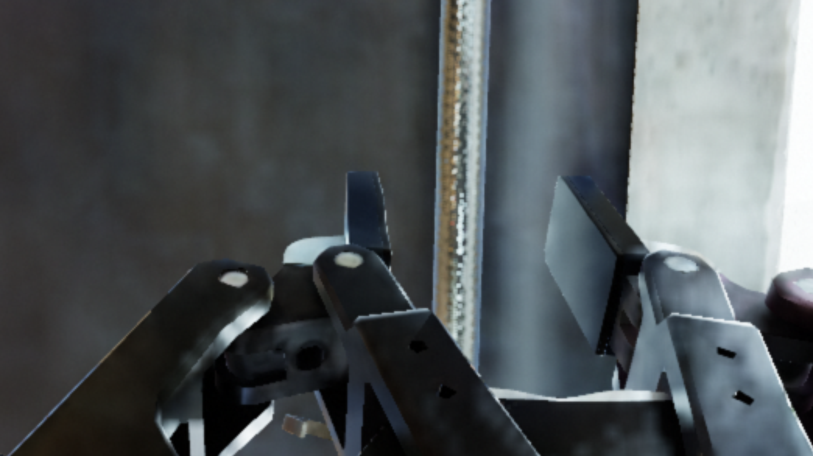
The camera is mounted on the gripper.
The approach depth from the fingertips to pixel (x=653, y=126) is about 3.8 centimetres.
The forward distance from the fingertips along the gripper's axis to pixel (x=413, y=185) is 8.5 centimetres.
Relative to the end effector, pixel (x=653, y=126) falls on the right.
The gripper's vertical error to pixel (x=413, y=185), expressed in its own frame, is 3.2 centimetres down.
